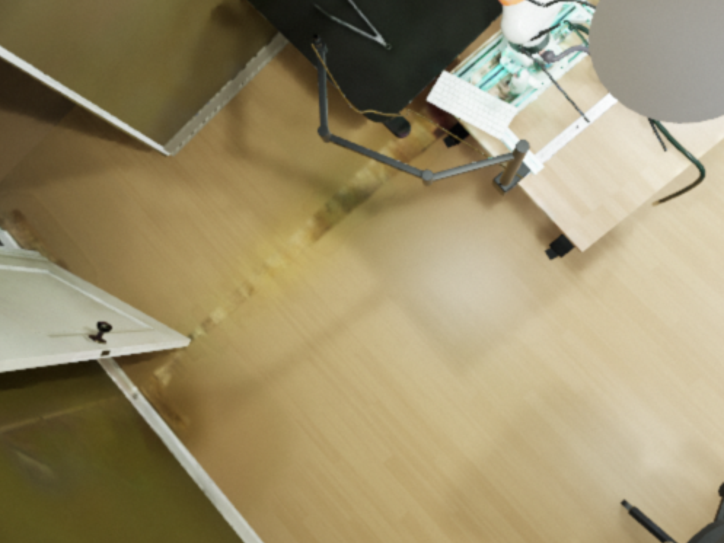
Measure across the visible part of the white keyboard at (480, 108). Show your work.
True span ≈ 27.8 cm
Endpoints: (434, 85), (508, 123)
Span in the image = √((508 - 434)² + (123 - 85)²) = 83 px
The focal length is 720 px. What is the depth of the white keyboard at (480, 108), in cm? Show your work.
Depth = focal length × true span / span in the image = 720 × 27.8 / 83 = 241.2 cm
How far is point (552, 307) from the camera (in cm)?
303.7
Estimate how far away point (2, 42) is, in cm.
210.3
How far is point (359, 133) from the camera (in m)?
3.283
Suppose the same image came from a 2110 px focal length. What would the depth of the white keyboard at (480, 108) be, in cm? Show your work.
Depth = focal length × true span / span in the image = 2110 × 27.8 / 83 = 706.7 cm
